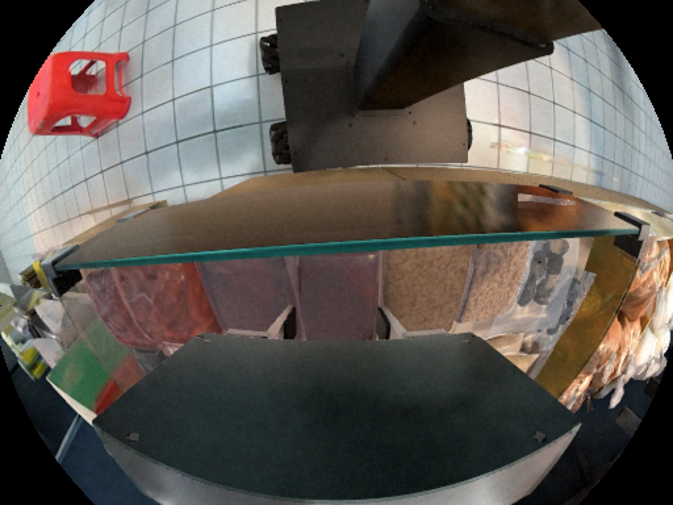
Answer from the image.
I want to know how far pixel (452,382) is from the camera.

~7.2 cm

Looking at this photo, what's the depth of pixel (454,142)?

~62.1 cm

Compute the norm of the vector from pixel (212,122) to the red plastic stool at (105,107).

~59.7 cm

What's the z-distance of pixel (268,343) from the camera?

~10.7 cm

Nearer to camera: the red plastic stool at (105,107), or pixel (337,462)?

Pixel (337,462)

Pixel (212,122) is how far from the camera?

~81.2 cm

